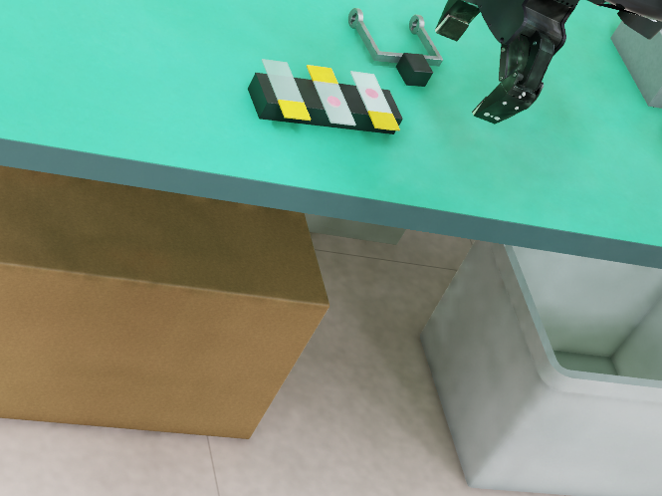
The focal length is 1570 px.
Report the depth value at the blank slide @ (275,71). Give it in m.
Close to 1.41 meters.
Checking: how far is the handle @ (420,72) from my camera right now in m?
It's roughly 1.51 meters from the lens.
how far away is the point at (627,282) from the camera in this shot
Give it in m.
2.63 meters or so.
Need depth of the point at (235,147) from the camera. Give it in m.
Somewhere near 1.34 meters.
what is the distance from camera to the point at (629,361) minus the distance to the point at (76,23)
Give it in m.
About 1.35 meters.
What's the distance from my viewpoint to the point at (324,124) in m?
1.41 meters or so.
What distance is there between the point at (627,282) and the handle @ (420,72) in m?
1.22 meters or so.
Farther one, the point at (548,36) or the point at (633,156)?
The more distant is the point at (633,156).
